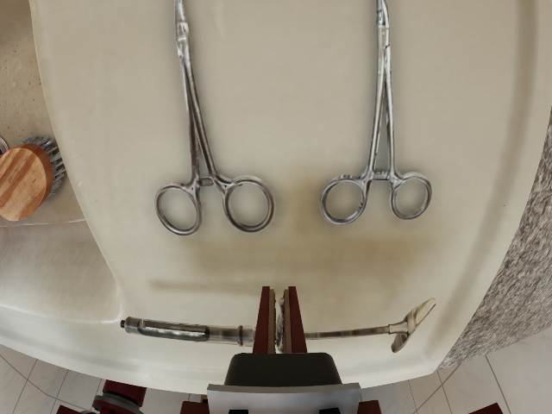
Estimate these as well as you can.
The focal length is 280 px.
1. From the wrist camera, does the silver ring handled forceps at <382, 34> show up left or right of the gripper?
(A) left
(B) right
B
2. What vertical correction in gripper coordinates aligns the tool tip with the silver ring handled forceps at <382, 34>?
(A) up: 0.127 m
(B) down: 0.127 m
A
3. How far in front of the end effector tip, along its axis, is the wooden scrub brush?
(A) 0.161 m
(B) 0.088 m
B
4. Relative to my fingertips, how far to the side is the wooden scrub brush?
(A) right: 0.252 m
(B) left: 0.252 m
B
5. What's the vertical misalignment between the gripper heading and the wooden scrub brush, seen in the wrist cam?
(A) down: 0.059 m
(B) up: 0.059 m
B
